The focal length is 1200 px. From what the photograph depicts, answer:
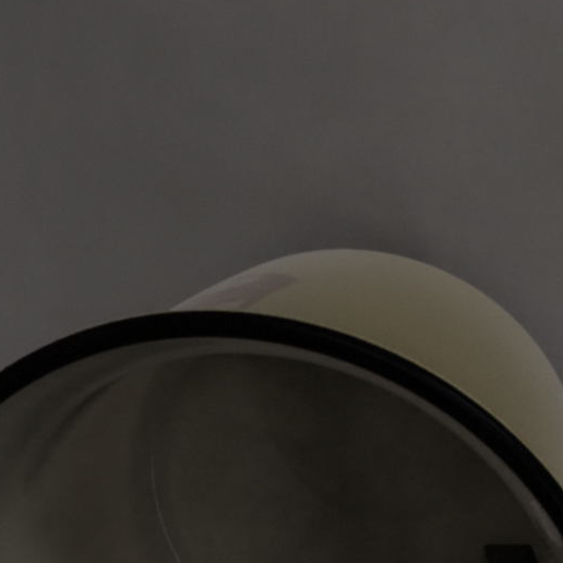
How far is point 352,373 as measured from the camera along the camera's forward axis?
0.138m

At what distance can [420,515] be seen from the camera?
21.4cm

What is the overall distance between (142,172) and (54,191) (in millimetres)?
21

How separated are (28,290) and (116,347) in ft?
0.460

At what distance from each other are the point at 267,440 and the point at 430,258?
2.39 inches

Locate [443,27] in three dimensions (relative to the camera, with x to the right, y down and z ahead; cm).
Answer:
(3.3, -5.2, 24.6)

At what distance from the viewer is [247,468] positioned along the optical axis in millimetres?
220

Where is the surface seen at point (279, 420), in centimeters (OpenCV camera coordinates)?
(0.0, 2.5, 21.7)

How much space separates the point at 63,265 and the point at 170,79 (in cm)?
4.8

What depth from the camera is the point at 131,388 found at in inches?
8.06

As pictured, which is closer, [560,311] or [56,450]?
[56,450]

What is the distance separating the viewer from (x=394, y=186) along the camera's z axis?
9.99 inches

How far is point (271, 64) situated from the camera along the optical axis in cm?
25.5

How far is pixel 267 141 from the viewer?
25.8 centimetres

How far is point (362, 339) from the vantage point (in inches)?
5.21

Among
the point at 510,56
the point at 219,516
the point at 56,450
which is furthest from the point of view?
the point at 510,56

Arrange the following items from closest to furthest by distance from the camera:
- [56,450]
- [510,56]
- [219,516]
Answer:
[56,450], [219,516], [510,56]

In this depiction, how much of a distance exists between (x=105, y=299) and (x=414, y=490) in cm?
9.2

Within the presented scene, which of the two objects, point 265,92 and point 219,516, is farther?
point 265,92

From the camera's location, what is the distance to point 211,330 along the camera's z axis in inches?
5.32

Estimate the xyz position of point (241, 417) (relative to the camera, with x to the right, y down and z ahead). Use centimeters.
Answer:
(-0.7, 2.5, 21.9)

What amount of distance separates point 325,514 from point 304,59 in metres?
0.096
